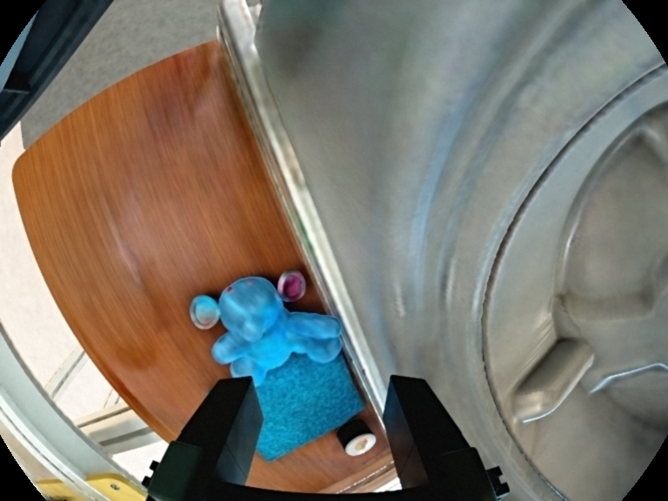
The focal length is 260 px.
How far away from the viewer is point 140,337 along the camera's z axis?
0.135 m

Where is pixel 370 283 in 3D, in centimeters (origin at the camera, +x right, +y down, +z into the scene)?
(1.5, 1.3, 10.3)

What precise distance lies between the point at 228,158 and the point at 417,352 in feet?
0.483

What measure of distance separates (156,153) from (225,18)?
0.281 ft

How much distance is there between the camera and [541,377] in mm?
108

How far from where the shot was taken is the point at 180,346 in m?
0.147

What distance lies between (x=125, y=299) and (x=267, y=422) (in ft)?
0.454

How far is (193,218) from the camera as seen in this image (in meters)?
0.139

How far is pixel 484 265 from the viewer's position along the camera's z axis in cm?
8.4

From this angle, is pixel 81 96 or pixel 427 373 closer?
pixel 427 373

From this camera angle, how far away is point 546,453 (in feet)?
0.304

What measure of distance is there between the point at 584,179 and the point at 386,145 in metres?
0.114

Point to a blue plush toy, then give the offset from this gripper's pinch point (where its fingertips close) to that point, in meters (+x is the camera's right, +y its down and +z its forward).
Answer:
(250,344), offset (-0.045, 0.001, 0.056)

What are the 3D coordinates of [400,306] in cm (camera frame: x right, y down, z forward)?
(2.6, 2.2, 9.9)

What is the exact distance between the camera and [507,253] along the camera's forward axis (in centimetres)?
8.5

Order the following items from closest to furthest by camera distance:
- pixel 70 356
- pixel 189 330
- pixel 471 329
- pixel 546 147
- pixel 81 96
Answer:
pixel 546 147, pixel 471 329, pixel 189 330, pixel 70 356, pixel 81 96

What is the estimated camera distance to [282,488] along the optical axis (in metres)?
0.203
